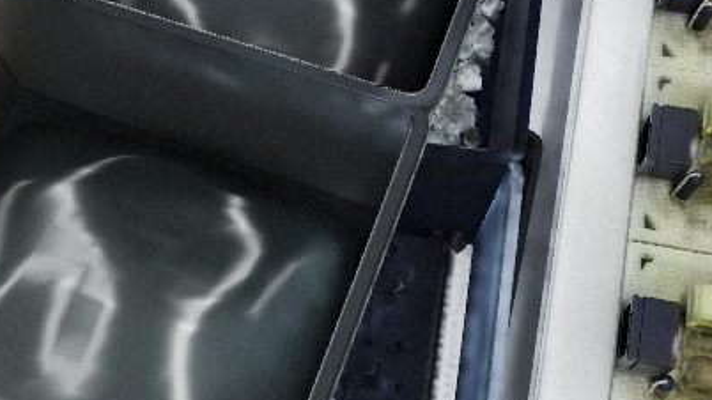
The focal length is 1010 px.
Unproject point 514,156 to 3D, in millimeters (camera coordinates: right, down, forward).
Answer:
(45, -13, 296)

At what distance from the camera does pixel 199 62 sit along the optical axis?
0.214 metres

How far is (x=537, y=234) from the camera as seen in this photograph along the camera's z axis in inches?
16.29

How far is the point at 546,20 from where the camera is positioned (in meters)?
0.445

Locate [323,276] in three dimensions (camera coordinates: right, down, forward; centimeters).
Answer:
(-0.8, 1.8, 24.1)

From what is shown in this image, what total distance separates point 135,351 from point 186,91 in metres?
0.061

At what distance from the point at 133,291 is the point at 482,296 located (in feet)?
0.399

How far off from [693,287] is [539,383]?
0.056m

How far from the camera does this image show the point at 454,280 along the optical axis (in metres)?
0.339

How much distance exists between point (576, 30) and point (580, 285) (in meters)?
0.144

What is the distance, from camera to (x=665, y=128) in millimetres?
344

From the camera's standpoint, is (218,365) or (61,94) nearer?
(218,365)

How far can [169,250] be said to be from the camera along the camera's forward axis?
0.233 m

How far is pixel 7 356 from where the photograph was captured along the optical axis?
0.225 meters

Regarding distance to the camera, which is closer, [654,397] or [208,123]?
[208,123]

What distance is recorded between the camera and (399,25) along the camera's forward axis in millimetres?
253

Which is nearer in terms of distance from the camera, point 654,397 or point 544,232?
point 654,397
